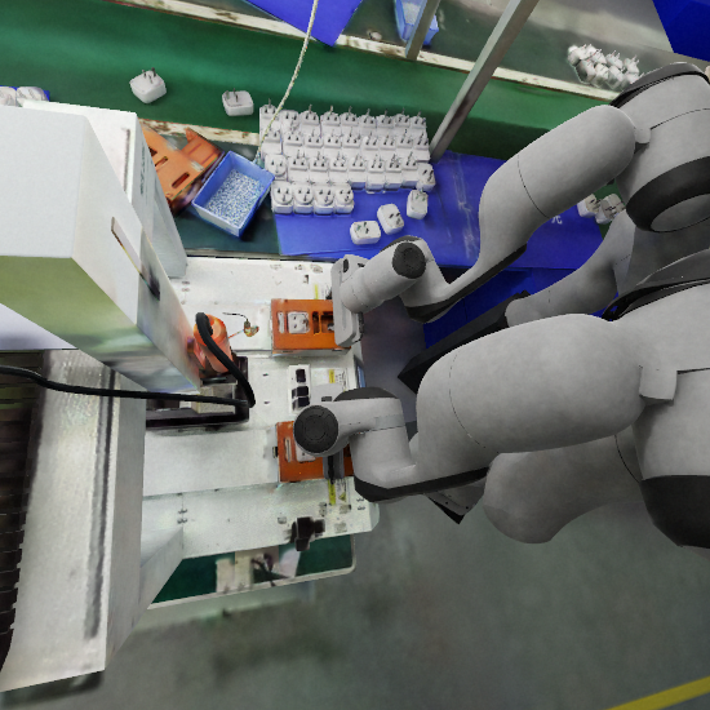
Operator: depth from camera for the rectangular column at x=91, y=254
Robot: 185 millimeters.
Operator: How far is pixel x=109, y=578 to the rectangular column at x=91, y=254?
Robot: 351 millimeters.
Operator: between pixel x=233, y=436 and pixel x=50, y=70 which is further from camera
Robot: Pixel x=50, y=70.
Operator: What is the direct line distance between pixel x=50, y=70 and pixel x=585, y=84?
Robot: 1883 millimeters.
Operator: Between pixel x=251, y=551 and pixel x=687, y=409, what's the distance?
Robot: 905 millimeters.
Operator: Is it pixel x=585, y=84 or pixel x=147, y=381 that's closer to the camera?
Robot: Pixel x=147, y=381.
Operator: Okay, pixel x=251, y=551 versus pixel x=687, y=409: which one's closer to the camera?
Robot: Pixel x=687, y=409.
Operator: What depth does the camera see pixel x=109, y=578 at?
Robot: 330 millimeters.
